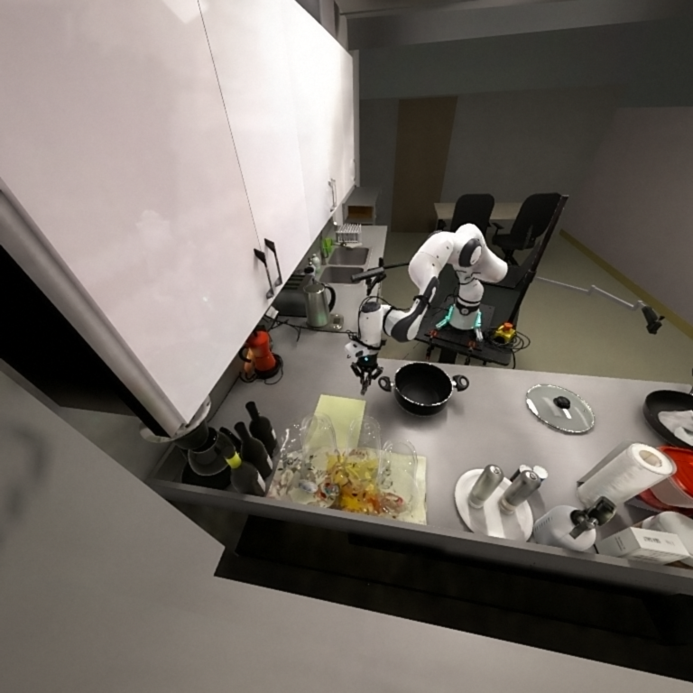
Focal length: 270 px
The red moka pot near 263,355 lies at roughly 127.1 centimetres from the camera.
Seen from the camera, the dark wine bottle near 246,480 lies at a depth of 81.1 centimetres.
The distance from the white sea salt box near 625,543 to the white paper towel roll near 612,477 is 15.6 centimetres.
The white sea salt box near 625,543 appears at a camera distance of 68.5 centimetres.
The estimated depth of the white paper towel roll near 612,477 from the camera is 75.8 centimetres.
A string stretched from the surface at 32,301 to the dark wine bottle near 246,480 would measure 66.5 centimetres.
